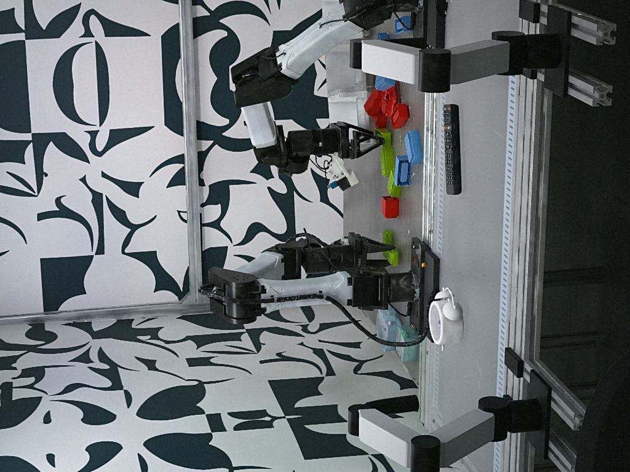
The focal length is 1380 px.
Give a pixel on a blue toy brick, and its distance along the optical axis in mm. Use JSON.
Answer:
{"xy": [411, 144], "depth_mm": 2878}

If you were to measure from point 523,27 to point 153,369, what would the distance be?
4.658 feet

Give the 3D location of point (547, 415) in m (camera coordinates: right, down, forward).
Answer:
(0.379, 0.293, 2.251)

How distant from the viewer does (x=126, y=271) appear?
3.592 m

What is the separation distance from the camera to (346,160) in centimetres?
353.7

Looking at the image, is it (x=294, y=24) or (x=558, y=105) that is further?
(x=558, y=105)

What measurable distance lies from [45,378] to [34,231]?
0.457 meters

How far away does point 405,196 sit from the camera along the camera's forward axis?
9.915ft

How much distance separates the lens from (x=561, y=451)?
7.315 ft

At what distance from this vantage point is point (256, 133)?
2.982 metres

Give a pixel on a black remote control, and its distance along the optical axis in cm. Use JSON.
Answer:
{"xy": [454, 136], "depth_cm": 259.8}

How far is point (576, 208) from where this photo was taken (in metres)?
4.030

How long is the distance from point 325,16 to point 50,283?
1.210m

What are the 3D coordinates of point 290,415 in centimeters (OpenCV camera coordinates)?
(-5.5, 39.6, 303.7)

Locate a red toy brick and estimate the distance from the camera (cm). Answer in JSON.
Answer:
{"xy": [391, 208], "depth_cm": 307.7}

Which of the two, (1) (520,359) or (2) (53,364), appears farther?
(2) (53,364)

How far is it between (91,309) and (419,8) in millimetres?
1355

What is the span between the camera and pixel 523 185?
2.304 metres

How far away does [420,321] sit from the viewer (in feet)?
9.455

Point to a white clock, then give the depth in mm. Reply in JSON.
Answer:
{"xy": [439, 318], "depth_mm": 2671}

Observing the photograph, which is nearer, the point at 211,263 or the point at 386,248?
the point at 386,248
